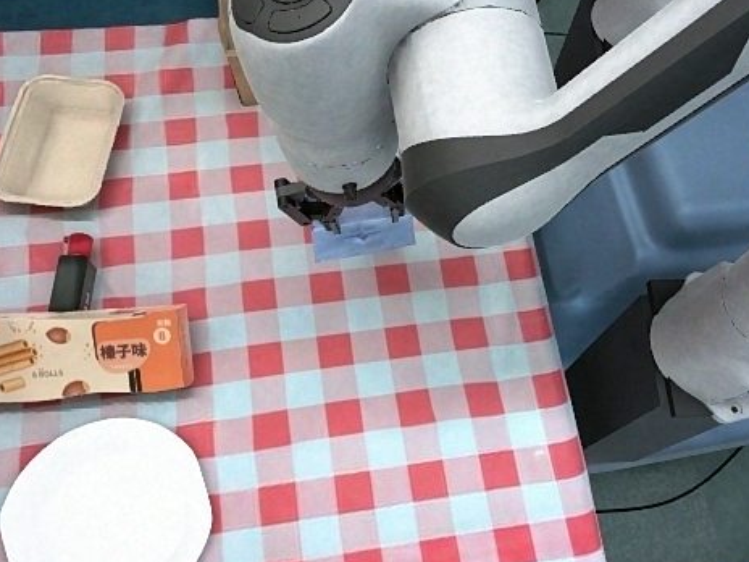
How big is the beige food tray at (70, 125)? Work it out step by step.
Real size: about 13.2 cm
Edges: (5, 128), (107, 158)
Apparent size = sqrt((107 - 5)^2 + (158 - 128)^2) = 106 px
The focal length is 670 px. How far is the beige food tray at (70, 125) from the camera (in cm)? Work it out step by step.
Depth = focal length * real size / apparent size = 670 * 13.2 / 106 = 83.4 cm
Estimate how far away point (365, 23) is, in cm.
34.6
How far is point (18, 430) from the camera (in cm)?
72.5
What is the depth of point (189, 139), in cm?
87.1
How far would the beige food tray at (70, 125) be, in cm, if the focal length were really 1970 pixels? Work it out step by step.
Depth = focal length * real size / apparent size = 1970 * 13.2 / 106 = 245.3 cm
